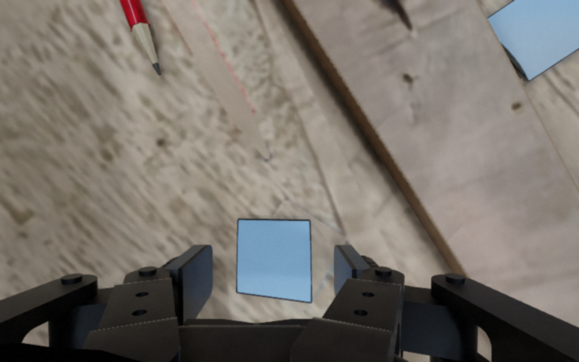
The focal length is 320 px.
- Ignore everything else; how wide is the small blue square at pixel (270, 243)?
- 3.6 centimeters
- In this picture, how far from the camera is the red pencil?
- 14.6 centimeters
